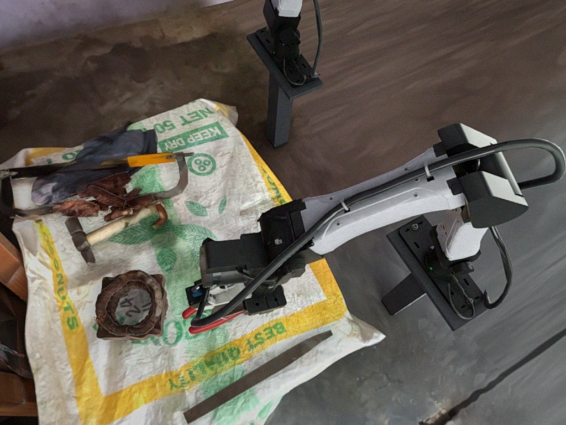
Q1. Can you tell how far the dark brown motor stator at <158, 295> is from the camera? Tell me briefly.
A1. Along the camera's viewing axis, the dark brown motor stator at <158, 295> is 74.4 cm out.

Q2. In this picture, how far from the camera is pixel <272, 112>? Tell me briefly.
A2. Pixel <272, 112> has a depth from the camera of 123.3 cm.

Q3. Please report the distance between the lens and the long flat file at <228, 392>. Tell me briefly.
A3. The long flat file at <228, 392> has a depth from the camera of 73.2 cm.

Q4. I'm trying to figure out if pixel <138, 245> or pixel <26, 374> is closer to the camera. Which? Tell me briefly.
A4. Looking at pixel <138, 245> and pixel <26, 374>, the camera sits closer to pixel <26, 374>.

